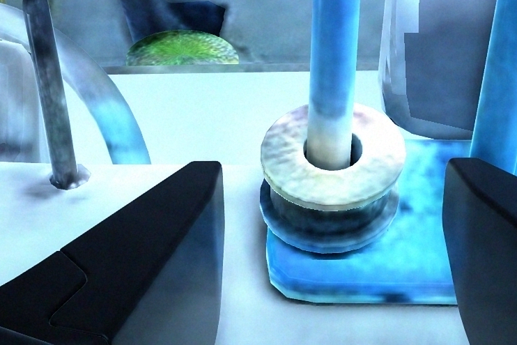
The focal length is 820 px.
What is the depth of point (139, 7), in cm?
76.4
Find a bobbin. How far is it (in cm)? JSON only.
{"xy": [338, 201], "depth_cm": 11.9}
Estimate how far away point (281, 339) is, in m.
0.122
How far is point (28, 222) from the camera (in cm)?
14.1
